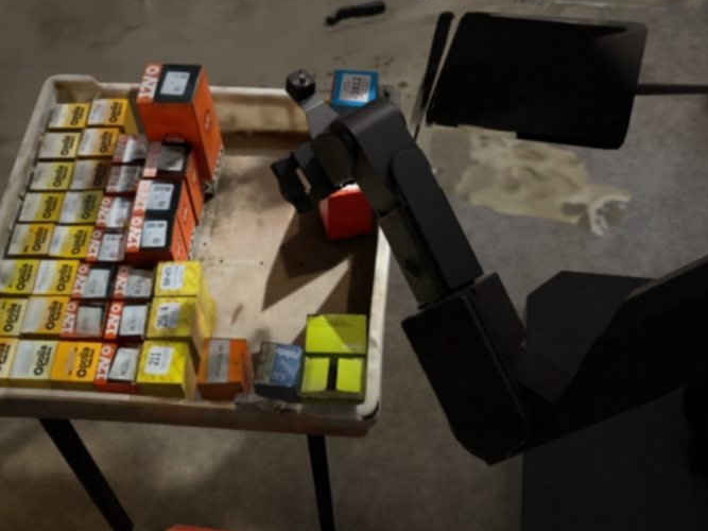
For the yellow box near (x=105, y=113) and the surface at (x=620, y=343), how much farther from the camera is the first? In feet, please.
1.6 ft
How far is the surface at (x=342, y=372) from where the picture was taken? In feet, please.
3.6 ft
So how far is the yellow box near (x=105, y=113) from the surface at (x=210, y=232)? In feet, please.
0.8 ft
camera to the surface at (x=200, y=170) distance pls
In feet, please.
4.4 ft
Which of the two, the surface at (x=568, y=294) or the surface at (x=338, y=215), is further from the camera?
the surface at (x=568, y=294)
Depth to the surface at (x=355, y=83), please. In feet, please.
4.4 ft
